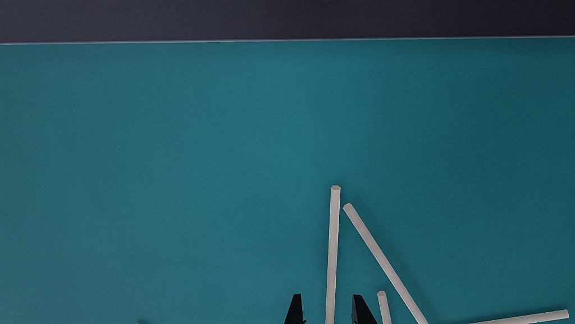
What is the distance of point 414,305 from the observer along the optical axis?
0.163m

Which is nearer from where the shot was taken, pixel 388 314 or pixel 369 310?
pixel 369 310

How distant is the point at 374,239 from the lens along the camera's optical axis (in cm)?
15.4

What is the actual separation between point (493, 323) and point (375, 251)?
0.039 meters

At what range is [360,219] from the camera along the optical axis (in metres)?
0.151

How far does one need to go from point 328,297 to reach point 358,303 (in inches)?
0.75

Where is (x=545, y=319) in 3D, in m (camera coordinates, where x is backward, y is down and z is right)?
(-0.168, 0.038, 0.063)

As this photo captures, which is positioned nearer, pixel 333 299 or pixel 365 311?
pixel 365 311

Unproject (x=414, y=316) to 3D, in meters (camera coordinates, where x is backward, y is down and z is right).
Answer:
(-0.165, 0.037, 0.030)

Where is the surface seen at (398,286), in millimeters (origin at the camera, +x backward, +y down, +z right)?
(-159, 29, 26)

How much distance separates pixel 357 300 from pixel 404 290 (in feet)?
0.059

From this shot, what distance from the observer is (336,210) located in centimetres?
15.1

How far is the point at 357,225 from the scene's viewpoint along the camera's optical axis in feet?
0.495

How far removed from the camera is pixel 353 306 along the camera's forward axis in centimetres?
14.9

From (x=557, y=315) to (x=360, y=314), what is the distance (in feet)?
0.188

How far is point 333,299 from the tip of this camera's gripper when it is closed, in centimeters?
1.0

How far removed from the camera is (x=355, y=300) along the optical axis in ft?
0.481

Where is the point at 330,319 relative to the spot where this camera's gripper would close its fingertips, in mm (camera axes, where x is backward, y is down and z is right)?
(-13, 7, 1)

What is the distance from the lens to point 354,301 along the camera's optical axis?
147mm

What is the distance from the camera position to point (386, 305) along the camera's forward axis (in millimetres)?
165
